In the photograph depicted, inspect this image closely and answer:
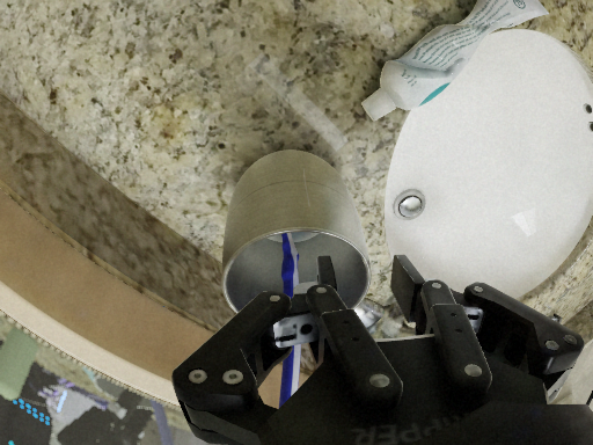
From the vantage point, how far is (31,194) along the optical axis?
0.16 m

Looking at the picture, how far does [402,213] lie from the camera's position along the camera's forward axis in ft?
1.48

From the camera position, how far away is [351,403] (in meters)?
0.07

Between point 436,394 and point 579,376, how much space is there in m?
0.70

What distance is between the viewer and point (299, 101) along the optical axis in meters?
0.21

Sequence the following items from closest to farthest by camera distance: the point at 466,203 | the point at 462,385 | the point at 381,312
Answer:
the point at 462,385 → the point at 381,312 → the point at 466,203

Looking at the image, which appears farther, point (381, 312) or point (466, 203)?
point (466, 203)

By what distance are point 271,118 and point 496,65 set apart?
0.958ft

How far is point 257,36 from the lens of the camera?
6.99 inches

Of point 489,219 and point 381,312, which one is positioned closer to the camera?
point 381,312

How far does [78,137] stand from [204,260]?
0.522 ft

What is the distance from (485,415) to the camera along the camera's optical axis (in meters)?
0.03

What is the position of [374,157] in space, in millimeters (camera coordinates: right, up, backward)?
(62, 52, -235)

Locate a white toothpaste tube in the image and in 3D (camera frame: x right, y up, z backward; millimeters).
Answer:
[412,87], at (75, 87, -175)

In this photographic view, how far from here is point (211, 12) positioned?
0.540 feet

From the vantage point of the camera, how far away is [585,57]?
0.570 feet

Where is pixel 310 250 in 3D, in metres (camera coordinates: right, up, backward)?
(0.011, -0.022, -0.237)

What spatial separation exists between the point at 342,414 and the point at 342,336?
0.02 meters
